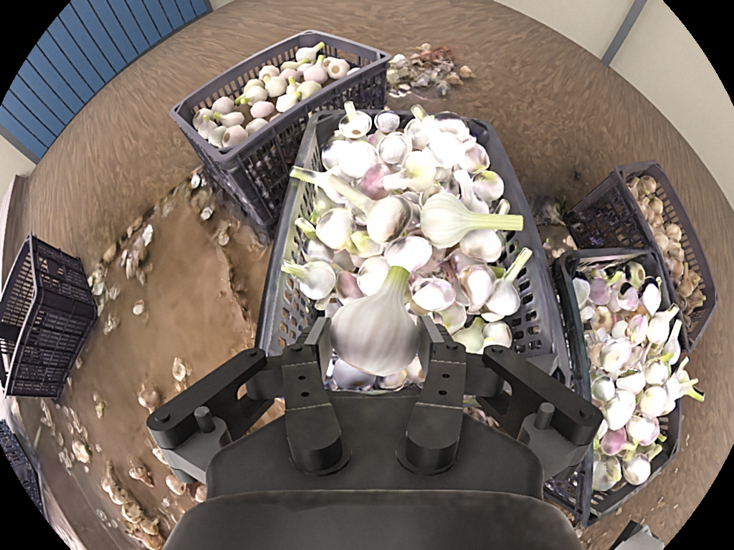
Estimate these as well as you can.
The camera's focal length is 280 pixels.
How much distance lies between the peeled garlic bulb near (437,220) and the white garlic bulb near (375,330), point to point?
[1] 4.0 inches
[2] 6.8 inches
2
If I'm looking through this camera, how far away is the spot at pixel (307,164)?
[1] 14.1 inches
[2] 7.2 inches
1
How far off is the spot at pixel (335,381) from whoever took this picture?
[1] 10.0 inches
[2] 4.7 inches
1
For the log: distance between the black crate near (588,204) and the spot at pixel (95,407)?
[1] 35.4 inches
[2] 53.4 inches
2
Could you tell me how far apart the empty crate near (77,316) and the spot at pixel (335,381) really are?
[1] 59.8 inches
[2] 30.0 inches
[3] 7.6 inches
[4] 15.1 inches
2
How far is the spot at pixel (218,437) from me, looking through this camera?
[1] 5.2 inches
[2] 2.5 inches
2
